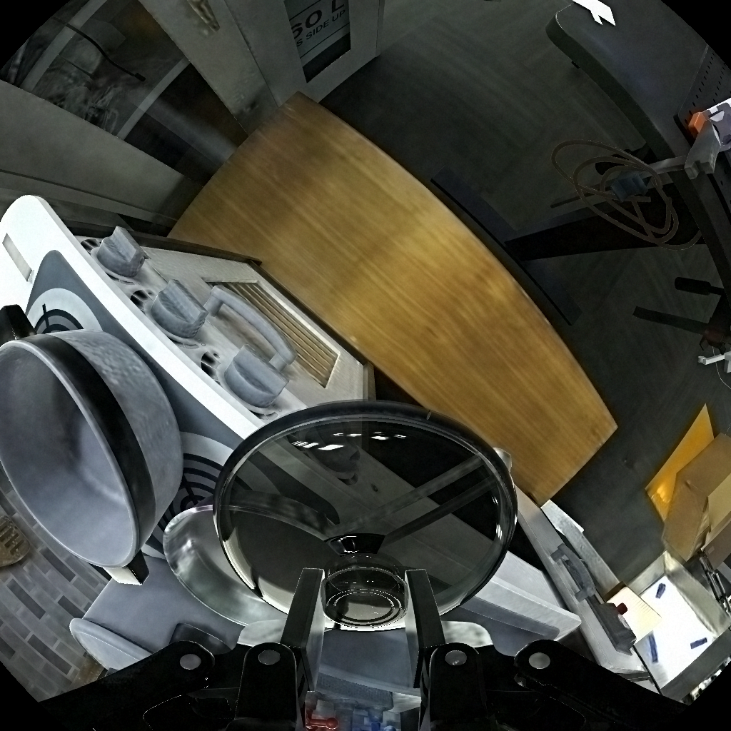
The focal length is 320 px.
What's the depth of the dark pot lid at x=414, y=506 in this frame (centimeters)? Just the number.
8.9

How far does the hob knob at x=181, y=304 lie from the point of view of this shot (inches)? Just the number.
7.4

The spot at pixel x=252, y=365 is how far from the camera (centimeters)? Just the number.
19.9

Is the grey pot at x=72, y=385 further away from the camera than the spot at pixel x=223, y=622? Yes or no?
No

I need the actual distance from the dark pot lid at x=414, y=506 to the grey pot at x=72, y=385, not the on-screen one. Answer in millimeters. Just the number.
129

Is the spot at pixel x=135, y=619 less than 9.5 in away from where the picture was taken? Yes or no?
Yes

